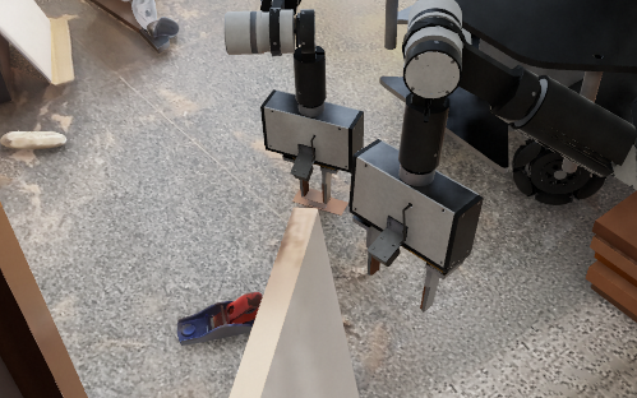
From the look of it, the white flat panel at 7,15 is 149.0 centimeters from the camera.
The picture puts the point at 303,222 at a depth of 57.7 centimeters.
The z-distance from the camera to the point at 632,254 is 106.4 centimeters.
